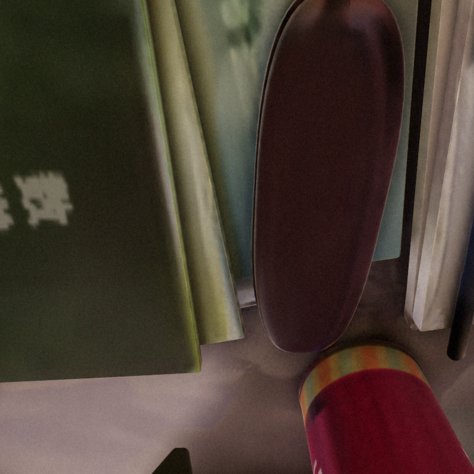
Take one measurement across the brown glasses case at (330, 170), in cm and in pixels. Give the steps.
Real size ≈ 5.6 cm
Edge pixels: (254, 162), (391, 178)
Size in the image = √((391 − 254)² + (178 − 162)²) = 138 px
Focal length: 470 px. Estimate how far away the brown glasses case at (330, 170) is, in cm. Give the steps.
Depth = focal length × real size ÷ size in the image = 470 × 5.6 ÷ 138 = 19.1 cm
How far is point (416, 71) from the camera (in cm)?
21.2
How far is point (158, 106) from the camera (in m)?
0.18
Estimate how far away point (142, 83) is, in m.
0.18
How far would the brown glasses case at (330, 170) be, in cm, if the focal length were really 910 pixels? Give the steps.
Depth = focal length × real size ÷ size in the image = 910 × 5.6 ÷ 138 = 36.9 cm
